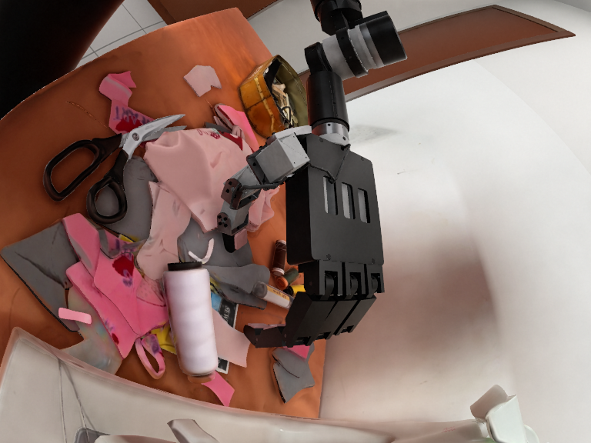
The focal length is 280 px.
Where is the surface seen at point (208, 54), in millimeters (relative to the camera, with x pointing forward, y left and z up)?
(420, 154, 297)

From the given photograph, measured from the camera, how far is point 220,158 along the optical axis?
1.124 feet

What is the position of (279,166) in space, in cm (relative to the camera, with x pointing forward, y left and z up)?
(24.8, 1.4, 5.0)

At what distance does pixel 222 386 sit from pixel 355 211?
24.5 cm

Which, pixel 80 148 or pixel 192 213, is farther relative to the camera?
pixel 192 213

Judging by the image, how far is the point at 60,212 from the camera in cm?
17.5

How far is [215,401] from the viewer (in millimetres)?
259

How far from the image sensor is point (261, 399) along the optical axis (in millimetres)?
320

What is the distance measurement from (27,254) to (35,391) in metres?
0.11

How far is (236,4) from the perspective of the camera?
51.27 inches

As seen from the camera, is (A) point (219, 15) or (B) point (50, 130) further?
(A) point (219, 15)

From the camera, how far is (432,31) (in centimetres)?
137.7

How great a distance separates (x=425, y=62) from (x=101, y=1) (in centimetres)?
138.5

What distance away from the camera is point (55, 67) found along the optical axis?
208mm

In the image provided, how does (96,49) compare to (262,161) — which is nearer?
(262,161)

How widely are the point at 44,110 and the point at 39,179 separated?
6.9 centimetres

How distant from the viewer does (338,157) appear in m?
0.29

